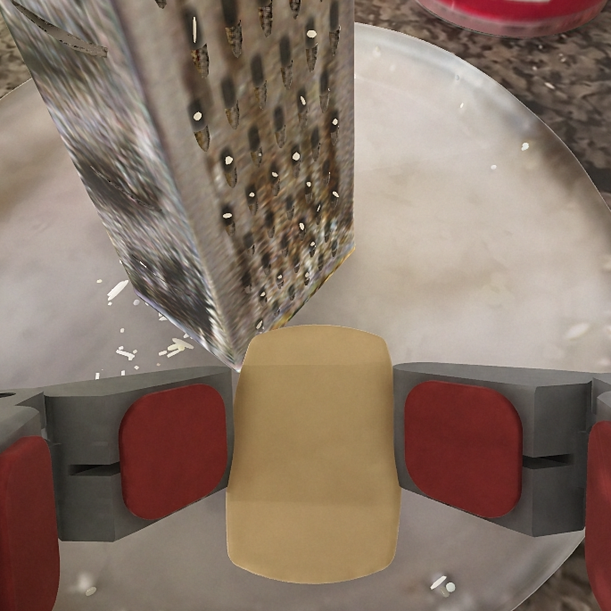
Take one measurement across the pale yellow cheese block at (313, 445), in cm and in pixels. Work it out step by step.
Actual size ≈ 7.6 cm
Opposite edges: (313, 324), (313, 584)
Size in pixels = 584 − 324 = 260 px
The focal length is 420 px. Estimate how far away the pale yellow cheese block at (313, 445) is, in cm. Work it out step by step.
Depth = focal length × actual size / size in pixels = 420 × 7.6 / 260 = 12.3 cm
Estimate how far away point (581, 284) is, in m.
0.20
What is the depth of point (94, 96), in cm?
9.5
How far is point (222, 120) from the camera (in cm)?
10.2
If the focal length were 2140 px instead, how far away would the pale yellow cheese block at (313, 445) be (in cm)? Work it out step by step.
Depth = focal length × actual size / size in pixels = 2140 × 7.6 / 260 = 62.6 cm
